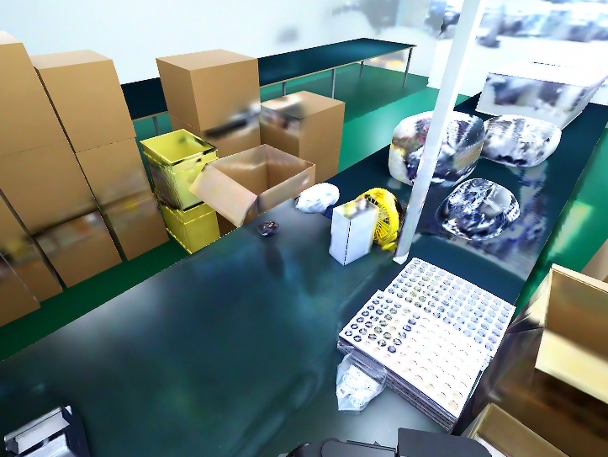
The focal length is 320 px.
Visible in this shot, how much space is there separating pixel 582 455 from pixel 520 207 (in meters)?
1.209

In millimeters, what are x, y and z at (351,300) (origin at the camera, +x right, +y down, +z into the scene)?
(196, 297, 1322)

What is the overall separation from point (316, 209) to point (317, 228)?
139mm

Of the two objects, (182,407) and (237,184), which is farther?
(237,184)

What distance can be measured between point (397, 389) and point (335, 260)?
24.61 inches

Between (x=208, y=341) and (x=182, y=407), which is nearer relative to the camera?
(x=182, y=407)

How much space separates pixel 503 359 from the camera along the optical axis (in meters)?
1.546

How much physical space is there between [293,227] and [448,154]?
99.1 cm

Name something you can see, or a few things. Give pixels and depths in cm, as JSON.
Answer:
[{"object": "white upright carton", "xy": [357, 228], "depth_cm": 137.8}]

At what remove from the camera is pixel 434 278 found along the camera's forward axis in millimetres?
1289

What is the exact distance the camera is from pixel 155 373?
3.477 feet

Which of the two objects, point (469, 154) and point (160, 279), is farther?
point (469, 154)

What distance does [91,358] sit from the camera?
1.092 meters

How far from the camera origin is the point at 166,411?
0.969 m

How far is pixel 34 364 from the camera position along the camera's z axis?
3.509ft

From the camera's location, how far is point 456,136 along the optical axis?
75.45 inches

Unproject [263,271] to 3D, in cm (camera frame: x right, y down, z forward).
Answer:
(-18.2, 19.3, 143.9)

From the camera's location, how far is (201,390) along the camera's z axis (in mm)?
1019
